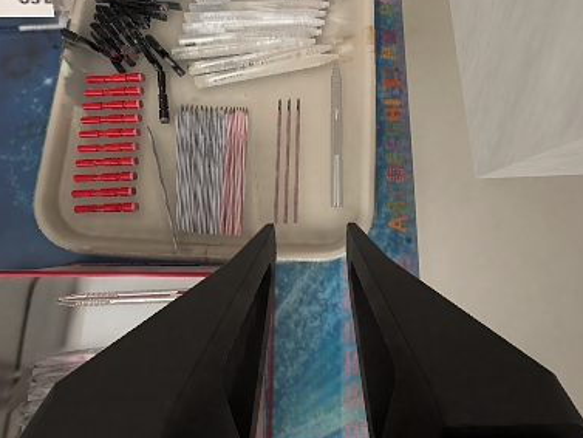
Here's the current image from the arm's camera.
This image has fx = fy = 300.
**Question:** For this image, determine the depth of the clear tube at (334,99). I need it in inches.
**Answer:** 9.2

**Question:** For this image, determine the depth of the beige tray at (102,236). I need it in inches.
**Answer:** 9.7

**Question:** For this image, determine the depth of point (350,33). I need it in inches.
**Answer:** 9.6

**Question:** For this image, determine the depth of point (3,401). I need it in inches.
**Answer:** 9.2

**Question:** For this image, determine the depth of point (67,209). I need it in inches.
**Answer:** 10.1

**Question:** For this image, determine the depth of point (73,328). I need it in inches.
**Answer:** 9.9

